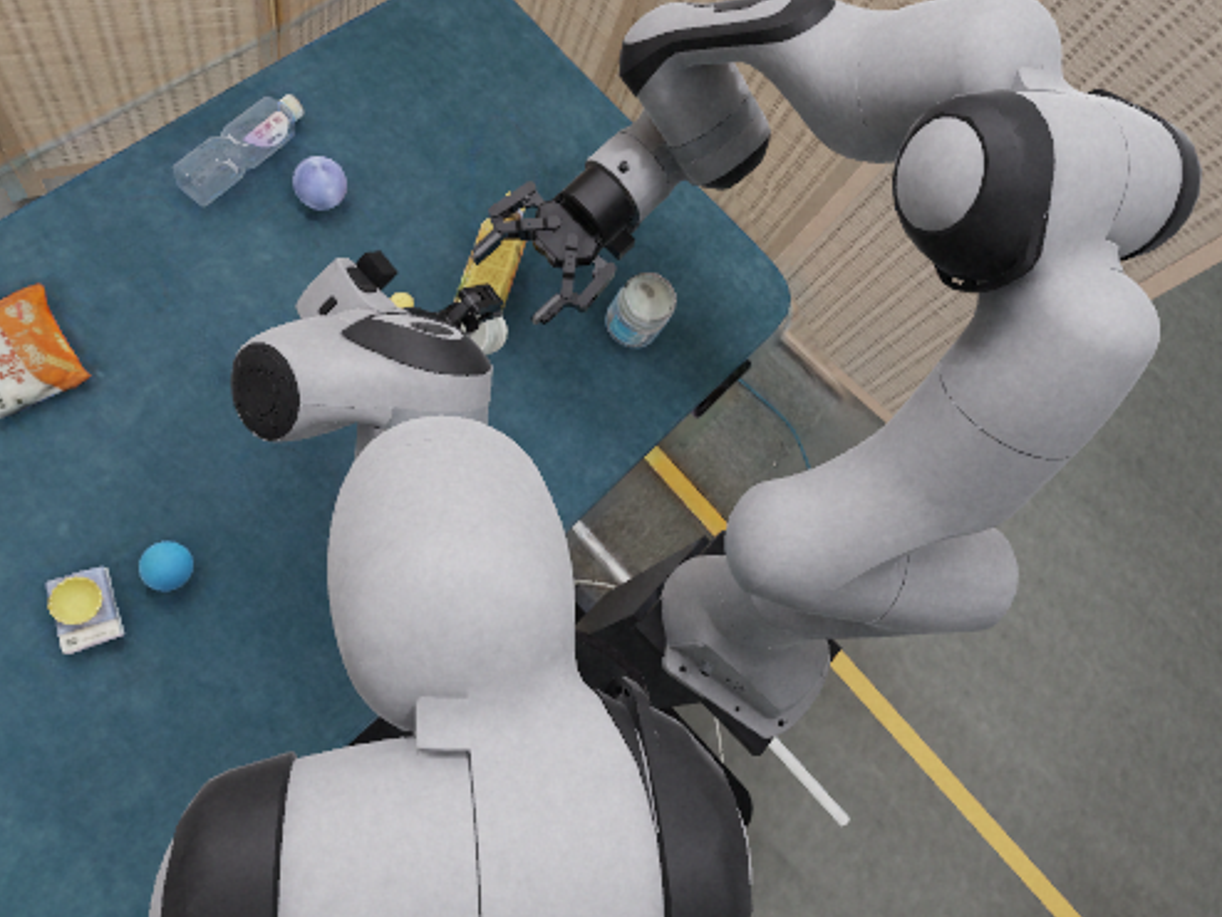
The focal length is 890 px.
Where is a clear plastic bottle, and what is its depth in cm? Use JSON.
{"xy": [254, 125], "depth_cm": 107.5}
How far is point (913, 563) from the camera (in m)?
0.711
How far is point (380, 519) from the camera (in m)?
0.358
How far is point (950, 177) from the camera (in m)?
0.529
